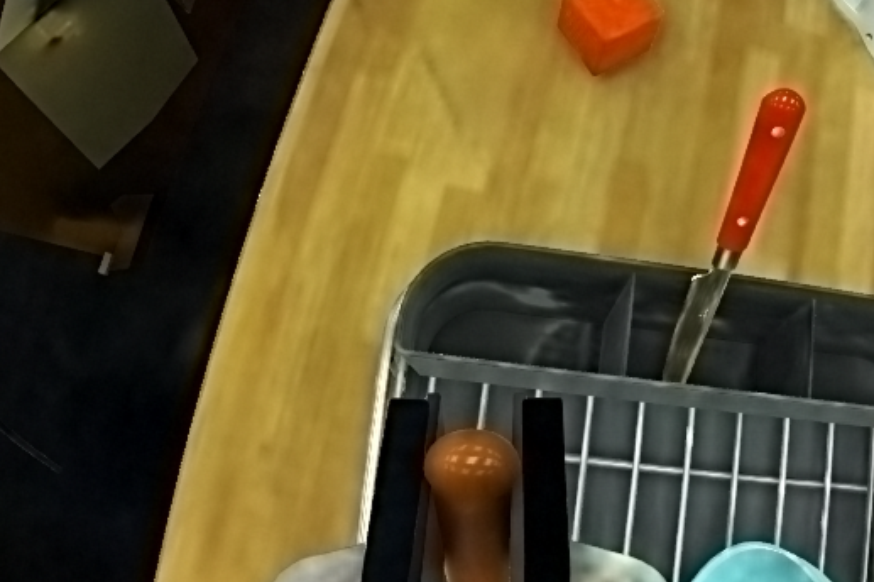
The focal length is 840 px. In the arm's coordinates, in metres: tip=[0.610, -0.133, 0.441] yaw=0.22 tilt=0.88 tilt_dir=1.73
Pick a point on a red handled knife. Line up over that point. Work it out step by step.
Red handled knife: at (790, 109)
Where the gripper would land: (467, 490)
Offset right in the picture ≈ 0.120 m
Offset up in the picture ≈ 0.138 m
Picture right, in the arm's axes = (cos(yaw), sin(yaw)) = (cos(0.22), sin(0.22)) = (0.976, 0.218)
Picture up, in the arm's axes = (-sin(yaw), cos(yaw)) = (-0.218, 0.976)
Move = offset right · picture right + offset up · picture up = 0.120 · (0.976, 0.218) + 0.138 · (-0.218, 0.976) = (0.087, 0.161) m
Goal = tip + move = (0.610, -0.133) + (0.087, 0.161) = (0.697, 0.028) m
Distance to move = √(0.087² + 0.161²) = 0.183 m
Lined up to begin with (within 0.02 m)? 0.183 ≥ 0.02, so no
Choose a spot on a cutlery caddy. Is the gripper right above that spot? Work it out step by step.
Cutlery caddy: at (873, 361)
Where the gripper would land: (467, 490)
Offset right in the picture ≈ 0.244 m
Offset up in the picture ≈ 0.074 m
Picture right, in the arm's axes = (cos(yaw), sin(yaw)) = (cos(0.22), sin(0.22)) = (0.976, 0.218)
Picture up, in the arm's axes = (-sin(yaw), cos(yaw)) = (-0.218, 0.976)
Move = offset right · picture right + offset up · picture up = 0.244 · (0.976, 0.218) + 0.074 · (-0.218, 0.976) = (0.222, 0.125) m
Goal = tip + move = (0.610, -0.133) + (0.222, 0.125) = (0.832, -0.008) m
Distance to move = √(0.222² + 0.125²) = 0.255 m
Lined up (within 0.02 m)? 0.255 ≥ 0.02, so no
